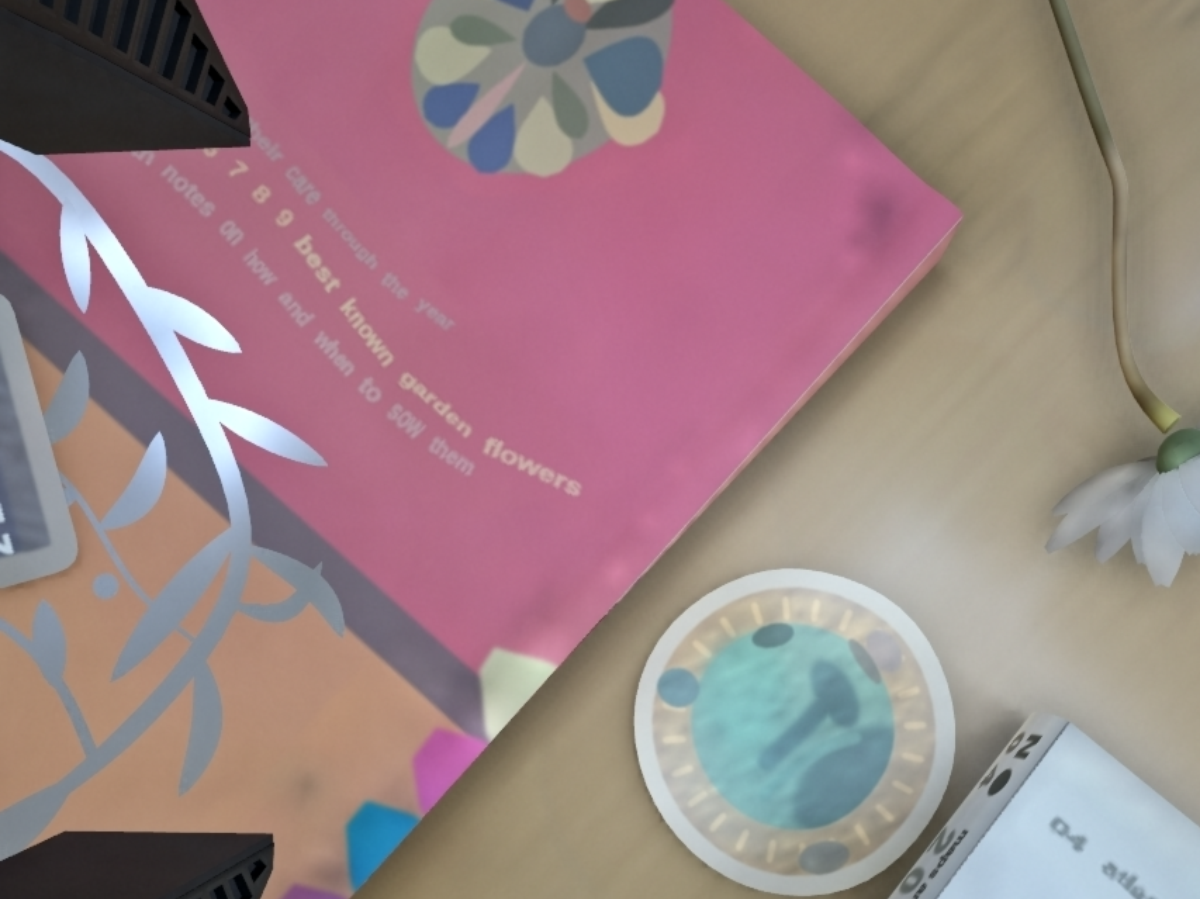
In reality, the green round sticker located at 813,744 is 6 centimetres wide.
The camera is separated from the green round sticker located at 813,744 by 31 centimetres.
